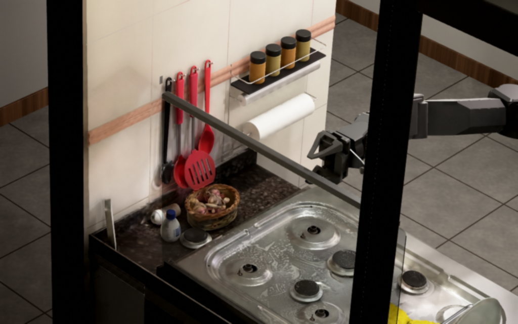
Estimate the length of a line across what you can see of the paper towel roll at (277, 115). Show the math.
True span ≈ 6.4 cm
Edge pixels: (273, 107), (284, 128)
Span in pixels = √((284 - 273)² + (128 - 107)²) = 24 px
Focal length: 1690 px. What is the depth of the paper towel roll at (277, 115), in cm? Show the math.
Depth = focal length × true span / span in pixels = 1690 × 6.4 / 24 = 450.7 cm
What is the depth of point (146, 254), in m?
4.36
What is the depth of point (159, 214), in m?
4.45
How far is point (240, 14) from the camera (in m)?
4.42
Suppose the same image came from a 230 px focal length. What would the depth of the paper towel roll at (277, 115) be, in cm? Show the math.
Depth = focal length × true span / span in pixels = 230 × 6.4 / 24 = 61.3 cm
